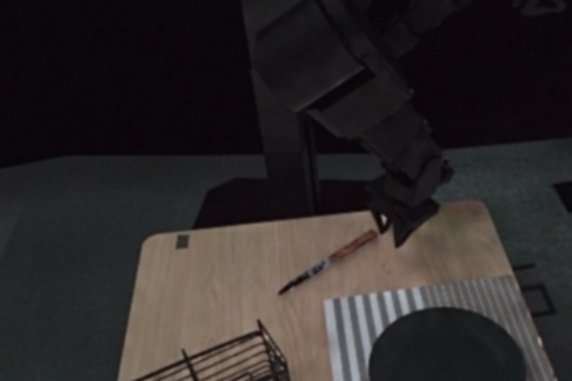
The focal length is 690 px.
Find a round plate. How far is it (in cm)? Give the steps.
Pixel: (456, 378)
Endpoints: (368, 371), (525, 371)
Size in pixels = 525 - 368 = 157 px
True size ≈ 21.1 cm
Distance = focal length × true size / size in pixels = 690 × 21.1 / 157 = 92.7 cm
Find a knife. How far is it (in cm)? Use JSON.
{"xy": [320, 267], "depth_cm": 111.6}
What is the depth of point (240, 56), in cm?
188.2
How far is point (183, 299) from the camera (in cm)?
107.6
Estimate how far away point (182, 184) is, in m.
2.307
